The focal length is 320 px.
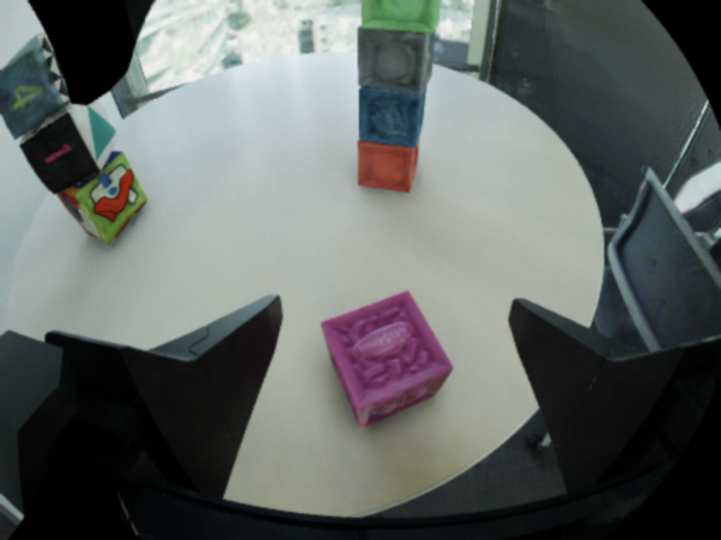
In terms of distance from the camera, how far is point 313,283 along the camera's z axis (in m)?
0.25

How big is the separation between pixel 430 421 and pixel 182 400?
168mm

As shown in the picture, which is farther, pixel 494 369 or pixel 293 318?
pixel 293 318

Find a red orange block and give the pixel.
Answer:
(392, 173)

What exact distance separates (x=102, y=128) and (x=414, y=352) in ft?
1.20

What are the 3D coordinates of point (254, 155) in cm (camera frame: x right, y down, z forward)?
(-13.6, -14.6, 37.4)

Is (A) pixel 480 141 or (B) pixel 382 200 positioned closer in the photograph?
(B) pixel 382 200

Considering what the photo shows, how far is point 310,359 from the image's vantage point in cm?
21.4

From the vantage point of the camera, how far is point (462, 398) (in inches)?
7.61

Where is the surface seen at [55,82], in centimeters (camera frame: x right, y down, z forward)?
(-26.5, -16.3, 15.0)

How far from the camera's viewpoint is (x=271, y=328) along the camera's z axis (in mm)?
102

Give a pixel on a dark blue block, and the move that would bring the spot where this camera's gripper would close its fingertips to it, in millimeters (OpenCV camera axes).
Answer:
(375, 104), offset (-1, -157, 135)

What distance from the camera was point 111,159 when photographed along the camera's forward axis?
0.26 m

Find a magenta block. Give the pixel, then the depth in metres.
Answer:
(382, 348), 0.162 metres

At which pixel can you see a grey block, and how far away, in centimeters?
[387,66], 21.7 centimeters

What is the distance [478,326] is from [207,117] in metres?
0.53

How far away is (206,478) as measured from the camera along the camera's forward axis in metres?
0.06

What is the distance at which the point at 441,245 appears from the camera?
0.28m

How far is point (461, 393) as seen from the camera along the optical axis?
0.20 metres

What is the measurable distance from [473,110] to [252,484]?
1.811 ft

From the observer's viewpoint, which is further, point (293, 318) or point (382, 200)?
point (382, 200)
